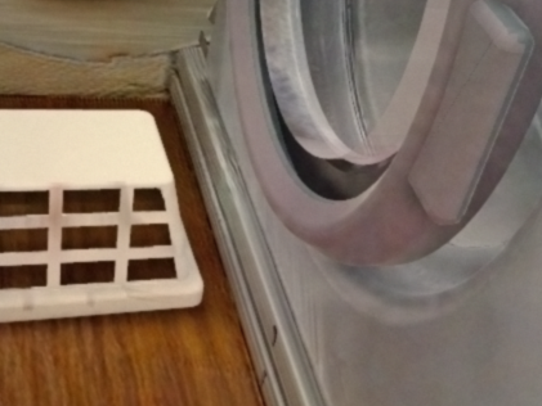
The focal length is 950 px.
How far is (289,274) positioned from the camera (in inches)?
16.77

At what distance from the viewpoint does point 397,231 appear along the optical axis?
0.932 ft

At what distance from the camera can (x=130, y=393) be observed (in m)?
0.420

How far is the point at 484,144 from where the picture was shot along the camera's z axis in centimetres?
23.5

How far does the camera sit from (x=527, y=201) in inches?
16.10

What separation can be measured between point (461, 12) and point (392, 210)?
0.067 m

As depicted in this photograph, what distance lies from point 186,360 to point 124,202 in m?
0.079

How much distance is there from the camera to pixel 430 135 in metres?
0.250

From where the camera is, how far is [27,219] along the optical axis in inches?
16.65

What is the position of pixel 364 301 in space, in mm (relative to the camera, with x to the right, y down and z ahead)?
(34, 36, 347)

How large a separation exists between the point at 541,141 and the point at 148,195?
0.214m

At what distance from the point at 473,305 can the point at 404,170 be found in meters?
0.045

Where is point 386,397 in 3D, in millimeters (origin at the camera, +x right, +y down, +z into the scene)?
(40, 67, 328)

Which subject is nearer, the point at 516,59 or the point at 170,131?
the point at 516,59

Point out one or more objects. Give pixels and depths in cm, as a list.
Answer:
- white plastic basket [113, 153]: 44.6 cm

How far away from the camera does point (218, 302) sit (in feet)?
1.561

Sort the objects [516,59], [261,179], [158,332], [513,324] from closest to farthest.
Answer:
[516,59], [513,324], [261,179], [158,332]

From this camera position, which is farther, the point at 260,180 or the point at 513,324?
the point at 260,180
